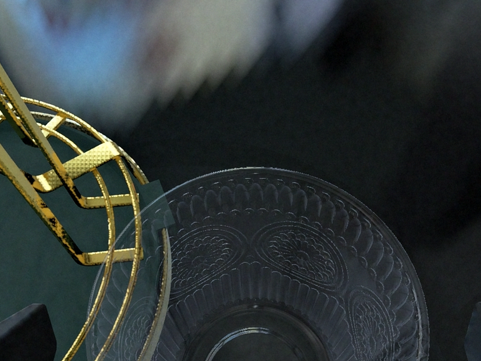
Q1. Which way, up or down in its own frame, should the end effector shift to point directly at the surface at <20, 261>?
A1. Down.

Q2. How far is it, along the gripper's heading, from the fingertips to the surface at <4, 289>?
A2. Around 8.1 centimeters.

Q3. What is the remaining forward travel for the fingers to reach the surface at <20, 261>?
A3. Around 9.3 centimeters.

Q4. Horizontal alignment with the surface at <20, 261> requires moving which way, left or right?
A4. Left.

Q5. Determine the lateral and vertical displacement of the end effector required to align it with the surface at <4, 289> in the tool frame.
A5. Left: 11.3 centimeters / down: 6.0 centimeters.

